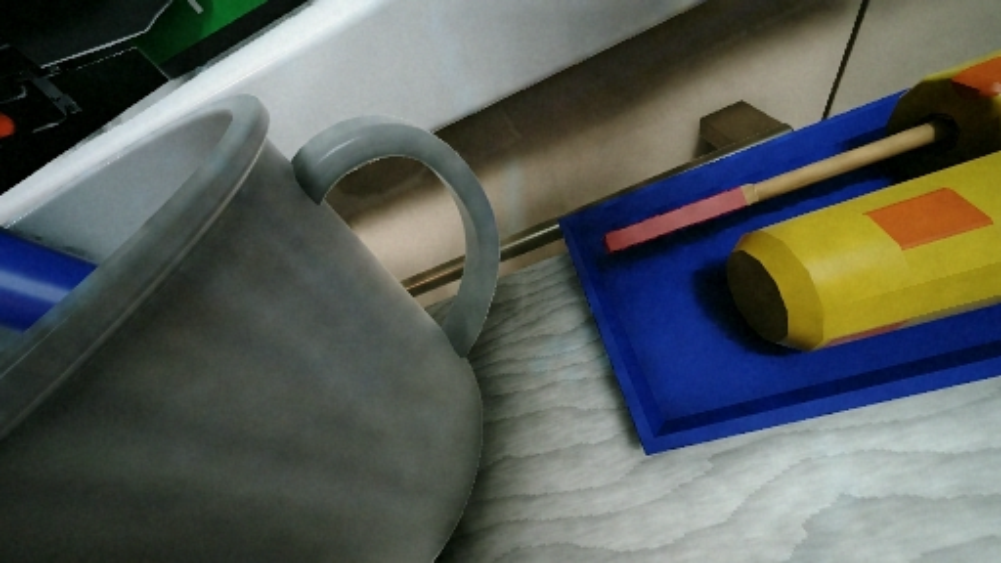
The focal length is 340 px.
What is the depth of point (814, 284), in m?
0.061
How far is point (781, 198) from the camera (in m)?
0.102
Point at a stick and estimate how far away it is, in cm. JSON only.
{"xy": [634, 233], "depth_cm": 9.2}
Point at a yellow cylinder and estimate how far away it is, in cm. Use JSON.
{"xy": [949, 217], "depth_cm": 5.8}
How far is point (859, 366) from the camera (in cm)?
7.2
